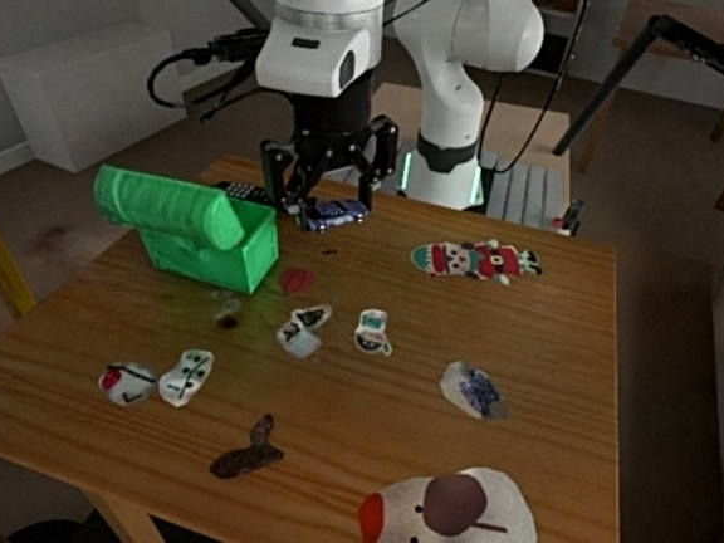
Which would the camera see as farther away: the toy car located at (342,210) or the spot at (290,541)?

the toy car located at (342,210)

The green treasure chest located at (234,239) — depth?

approx. 50.5 centimeters

How far into the scene is the spot at (250,278), counting from the camera?

approx. 56.0 centimeters

